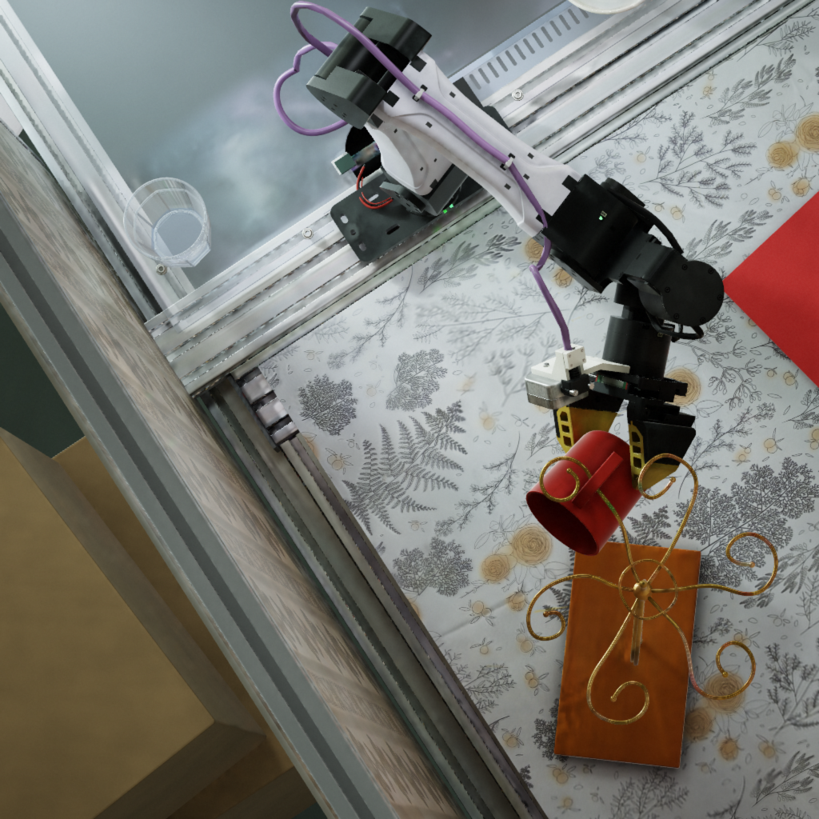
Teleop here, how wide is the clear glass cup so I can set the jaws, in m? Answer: 0.09 m
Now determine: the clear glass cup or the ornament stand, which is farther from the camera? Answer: the clear glass cup
